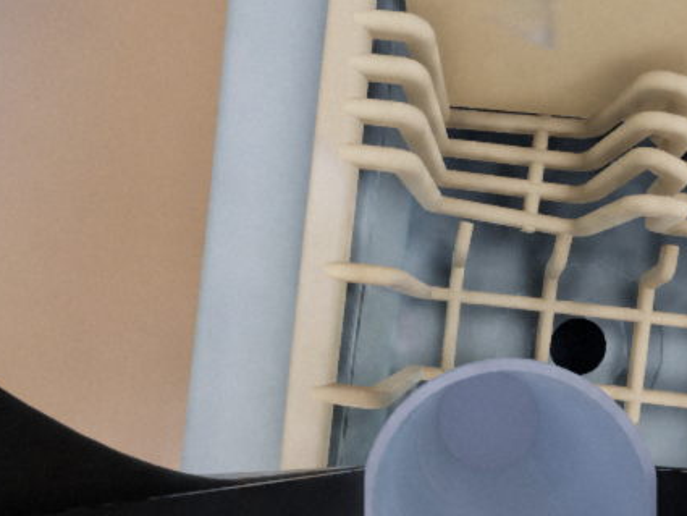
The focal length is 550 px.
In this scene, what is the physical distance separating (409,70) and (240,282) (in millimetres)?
54

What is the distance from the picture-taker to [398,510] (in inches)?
3.95

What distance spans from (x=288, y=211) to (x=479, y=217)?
52 mm

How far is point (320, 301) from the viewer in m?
0.11

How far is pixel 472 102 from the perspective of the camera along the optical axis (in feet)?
0.47

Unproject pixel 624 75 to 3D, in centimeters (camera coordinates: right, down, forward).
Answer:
(6.6, -4.3, 12.4)

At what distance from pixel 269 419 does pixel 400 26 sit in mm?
82

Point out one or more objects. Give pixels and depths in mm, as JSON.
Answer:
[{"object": "yellow dish rack", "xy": [631, 55], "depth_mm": 118}, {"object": "blue cup", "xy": [518, 458], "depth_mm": 145}]

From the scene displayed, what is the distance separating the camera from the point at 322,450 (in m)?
0.11

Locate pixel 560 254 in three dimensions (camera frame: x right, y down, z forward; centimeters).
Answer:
(5.7, -0.1, 13.9)

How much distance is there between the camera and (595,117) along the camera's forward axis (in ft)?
0.44

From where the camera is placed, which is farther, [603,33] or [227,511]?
[603,33]

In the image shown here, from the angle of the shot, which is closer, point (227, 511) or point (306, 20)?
point (227, 511)

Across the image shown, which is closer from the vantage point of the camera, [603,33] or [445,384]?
[445,384]

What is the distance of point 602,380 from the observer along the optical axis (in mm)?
154

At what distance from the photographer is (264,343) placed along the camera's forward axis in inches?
4.63

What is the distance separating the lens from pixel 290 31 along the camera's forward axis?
12.2cm
